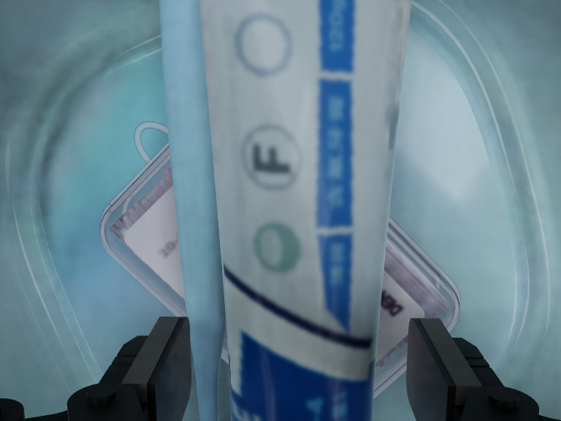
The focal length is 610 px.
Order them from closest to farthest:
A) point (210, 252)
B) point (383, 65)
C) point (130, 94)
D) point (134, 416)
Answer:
1. point (134, 416)
2. point (383, 65)
3. point (210, 252)
4. point (130, 94)

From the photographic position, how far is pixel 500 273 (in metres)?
0.198

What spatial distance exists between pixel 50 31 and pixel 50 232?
0.206ft

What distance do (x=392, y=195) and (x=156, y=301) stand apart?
0.084 m

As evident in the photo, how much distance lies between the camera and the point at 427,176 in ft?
0.627

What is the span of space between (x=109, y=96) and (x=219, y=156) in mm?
60

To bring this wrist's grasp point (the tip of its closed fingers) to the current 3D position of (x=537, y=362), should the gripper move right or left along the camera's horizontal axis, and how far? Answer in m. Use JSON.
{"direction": "right", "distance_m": 0.081}

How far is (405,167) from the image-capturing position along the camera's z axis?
0.625 feet

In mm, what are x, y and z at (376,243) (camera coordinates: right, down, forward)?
(23, 8, 147)

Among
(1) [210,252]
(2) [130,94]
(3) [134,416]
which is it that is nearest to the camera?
(3) [134,416]

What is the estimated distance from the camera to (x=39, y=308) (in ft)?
0.670

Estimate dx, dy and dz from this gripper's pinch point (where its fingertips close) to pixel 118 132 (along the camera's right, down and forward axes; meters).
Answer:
(-0.055, -0.061, 0.037)

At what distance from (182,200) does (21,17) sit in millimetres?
67

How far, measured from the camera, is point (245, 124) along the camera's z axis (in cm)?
14.1

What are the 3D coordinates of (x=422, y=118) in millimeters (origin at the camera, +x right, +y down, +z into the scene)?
(43, -28, 188)

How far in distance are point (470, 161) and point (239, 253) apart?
3.37 inches

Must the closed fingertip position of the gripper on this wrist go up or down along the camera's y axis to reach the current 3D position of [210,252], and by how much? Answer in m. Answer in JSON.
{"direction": "up", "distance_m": 0.025}

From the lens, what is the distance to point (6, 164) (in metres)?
0.194

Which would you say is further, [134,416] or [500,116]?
[500,116]

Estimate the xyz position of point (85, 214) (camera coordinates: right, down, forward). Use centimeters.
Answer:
(-6.2, 0.1, 19.6)

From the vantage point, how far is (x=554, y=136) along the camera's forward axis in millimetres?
180

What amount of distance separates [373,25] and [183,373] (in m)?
0.093

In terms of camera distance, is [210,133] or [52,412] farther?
[52,412]

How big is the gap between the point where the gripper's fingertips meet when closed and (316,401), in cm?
1.2

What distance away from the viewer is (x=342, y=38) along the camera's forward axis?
138 mm

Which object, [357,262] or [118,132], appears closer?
[357,262]

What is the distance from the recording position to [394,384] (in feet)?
0.677
